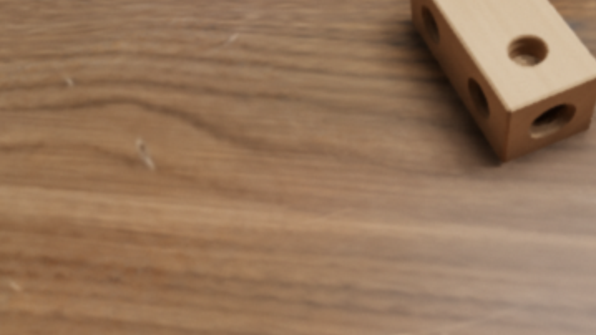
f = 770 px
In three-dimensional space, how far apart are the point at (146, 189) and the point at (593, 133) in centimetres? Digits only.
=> 12.8
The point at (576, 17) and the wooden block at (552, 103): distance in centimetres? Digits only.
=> 5.4
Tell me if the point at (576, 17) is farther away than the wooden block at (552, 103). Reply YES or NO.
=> YES.
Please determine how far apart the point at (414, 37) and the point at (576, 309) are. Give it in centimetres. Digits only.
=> 9.6
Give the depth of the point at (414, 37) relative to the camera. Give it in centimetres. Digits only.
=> 24.2
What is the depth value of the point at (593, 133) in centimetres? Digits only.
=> 21.5
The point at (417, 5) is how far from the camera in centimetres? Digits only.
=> 23.2
